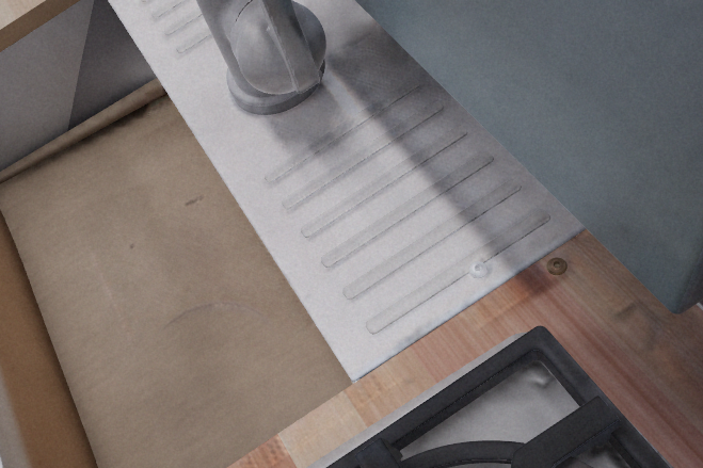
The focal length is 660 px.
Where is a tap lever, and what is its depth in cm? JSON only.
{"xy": [269, 60], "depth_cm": 25.9}
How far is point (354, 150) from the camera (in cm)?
29.4
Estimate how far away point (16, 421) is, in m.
0.32
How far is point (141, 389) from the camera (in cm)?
37.8
